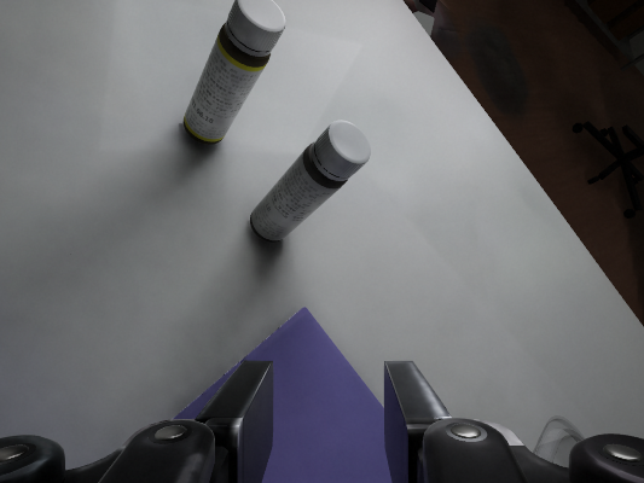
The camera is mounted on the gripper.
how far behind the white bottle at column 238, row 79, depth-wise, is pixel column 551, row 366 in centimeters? 12.5 cm
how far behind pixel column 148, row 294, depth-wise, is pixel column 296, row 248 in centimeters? 4.7 cm
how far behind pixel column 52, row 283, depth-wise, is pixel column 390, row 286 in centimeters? 8.7 cm
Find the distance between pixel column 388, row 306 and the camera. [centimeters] 24.3 cm
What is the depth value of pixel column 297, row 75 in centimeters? 27.8 cm
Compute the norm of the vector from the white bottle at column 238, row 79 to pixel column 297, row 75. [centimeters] 11.0 cm
